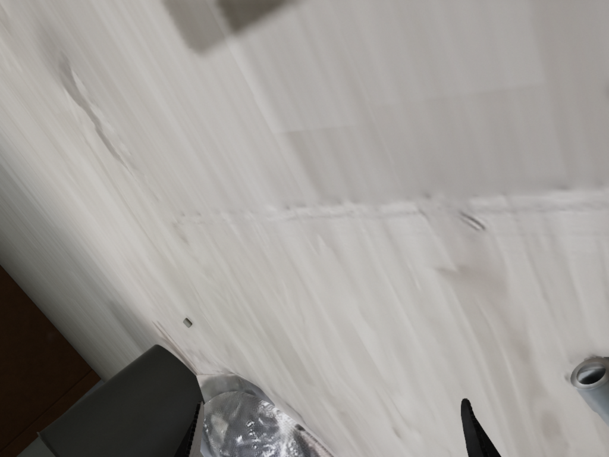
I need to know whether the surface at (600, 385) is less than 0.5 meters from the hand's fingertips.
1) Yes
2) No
1
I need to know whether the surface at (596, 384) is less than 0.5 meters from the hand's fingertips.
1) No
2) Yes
2
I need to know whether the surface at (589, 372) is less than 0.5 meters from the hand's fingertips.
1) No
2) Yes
2
